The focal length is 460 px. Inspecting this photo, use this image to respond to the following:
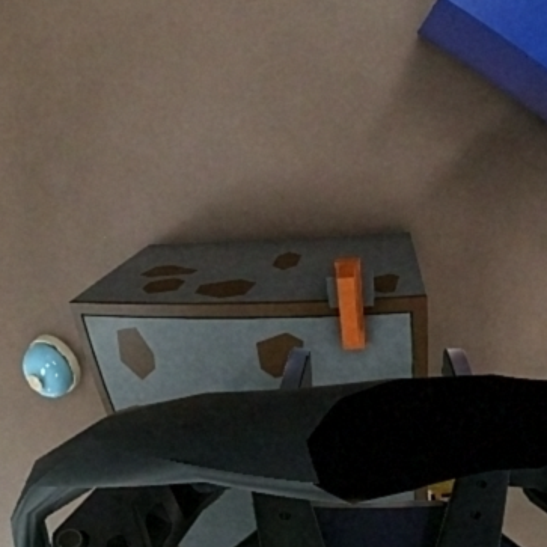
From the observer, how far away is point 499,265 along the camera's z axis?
1.098ft

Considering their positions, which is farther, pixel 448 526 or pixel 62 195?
pixel 62 195

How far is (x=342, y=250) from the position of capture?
0.317 metres

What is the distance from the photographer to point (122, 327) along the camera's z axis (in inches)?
10.93

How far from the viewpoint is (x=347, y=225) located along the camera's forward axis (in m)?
0.349

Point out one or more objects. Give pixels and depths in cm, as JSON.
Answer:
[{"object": "light-blue dome", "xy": [55, 363], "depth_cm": 43.9}]

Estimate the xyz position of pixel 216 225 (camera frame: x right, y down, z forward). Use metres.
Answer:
(-0.047, -0.038, 0.372)

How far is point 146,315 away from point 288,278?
89 mm

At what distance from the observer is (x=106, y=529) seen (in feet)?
0.278

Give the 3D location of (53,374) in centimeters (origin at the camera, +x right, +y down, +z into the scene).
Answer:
(-23.0, 10.7, 43.6)

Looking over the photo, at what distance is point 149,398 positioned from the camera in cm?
29.5

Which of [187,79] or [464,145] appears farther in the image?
[187,79]

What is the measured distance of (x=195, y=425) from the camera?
2.2cm

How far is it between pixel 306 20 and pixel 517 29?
175 millimetres

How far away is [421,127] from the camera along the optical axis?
31.0cm

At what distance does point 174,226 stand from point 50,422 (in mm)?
334

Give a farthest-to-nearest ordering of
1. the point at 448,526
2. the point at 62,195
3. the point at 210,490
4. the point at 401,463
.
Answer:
the point at 62,195 → the point at 210,490 → the point at 448,526 → the point at 401,463

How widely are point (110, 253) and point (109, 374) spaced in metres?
0.143
